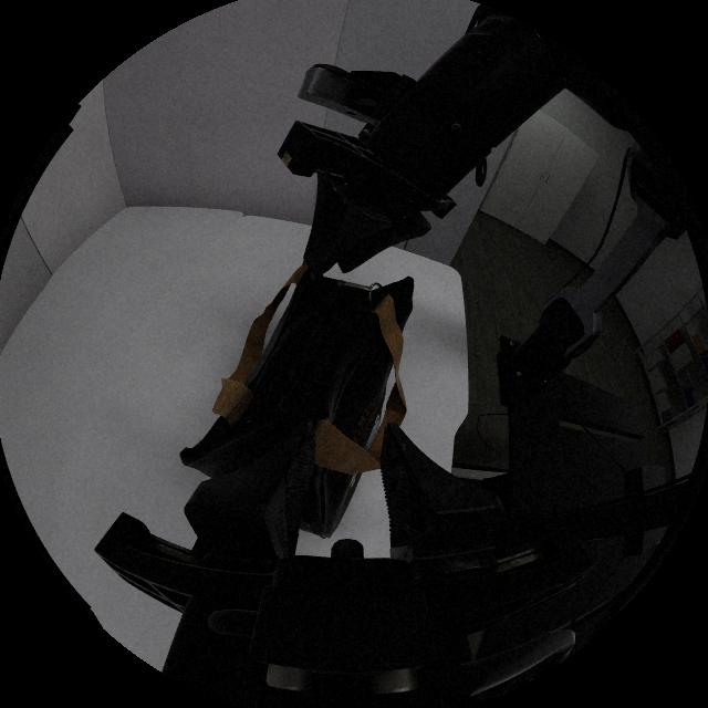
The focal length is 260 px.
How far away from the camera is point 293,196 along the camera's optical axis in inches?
22.30

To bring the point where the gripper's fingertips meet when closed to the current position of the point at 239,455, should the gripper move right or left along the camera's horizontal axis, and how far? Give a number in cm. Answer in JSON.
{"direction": "left", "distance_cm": 8.7}

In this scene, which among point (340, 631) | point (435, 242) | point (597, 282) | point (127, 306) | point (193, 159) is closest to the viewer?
point (340, 631)

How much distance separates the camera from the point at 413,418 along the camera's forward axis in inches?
14.25

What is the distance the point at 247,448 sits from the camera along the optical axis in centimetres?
17.4

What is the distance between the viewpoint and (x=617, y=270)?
19.9 cm

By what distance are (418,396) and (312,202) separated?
0.54 m

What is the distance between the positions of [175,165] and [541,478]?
117.0 cm

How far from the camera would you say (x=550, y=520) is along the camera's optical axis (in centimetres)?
23.1

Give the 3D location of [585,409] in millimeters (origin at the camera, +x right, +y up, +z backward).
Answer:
(557, -134, -428)

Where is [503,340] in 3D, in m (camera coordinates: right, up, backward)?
(0.309, 0.029, -0.467)

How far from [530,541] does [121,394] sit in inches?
26.51

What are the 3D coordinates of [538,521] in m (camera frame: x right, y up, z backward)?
(0.272, -0.248, -0.252)

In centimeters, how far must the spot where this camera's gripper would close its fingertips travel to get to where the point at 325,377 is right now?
6.3

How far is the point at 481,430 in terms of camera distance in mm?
1182

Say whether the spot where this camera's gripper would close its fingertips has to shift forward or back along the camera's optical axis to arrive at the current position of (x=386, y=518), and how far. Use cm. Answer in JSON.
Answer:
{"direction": "forward", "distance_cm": 15.9}

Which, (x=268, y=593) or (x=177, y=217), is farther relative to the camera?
(x=177, y=217)

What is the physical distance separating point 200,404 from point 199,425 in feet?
0.10

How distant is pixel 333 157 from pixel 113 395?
0.46 m

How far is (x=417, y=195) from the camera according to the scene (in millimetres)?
109

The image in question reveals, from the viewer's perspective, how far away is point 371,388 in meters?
0.22

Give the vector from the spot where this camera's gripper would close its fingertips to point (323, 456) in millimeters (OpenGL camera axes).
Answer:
(-16, -22, -27)

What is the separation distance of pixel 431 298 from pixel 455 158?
0.44 meters

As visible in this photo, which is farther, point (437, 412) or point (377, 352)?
point (437, 412)

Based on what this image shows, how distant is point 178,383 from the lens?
32.3cm

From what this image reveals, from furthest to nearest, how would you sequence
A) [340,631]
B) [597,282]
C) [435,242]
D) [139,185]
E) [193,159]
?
[435,242] > [139,185] > [193,159] > [597,282] > [340,631]

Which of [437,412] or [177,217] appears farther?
[177,217]
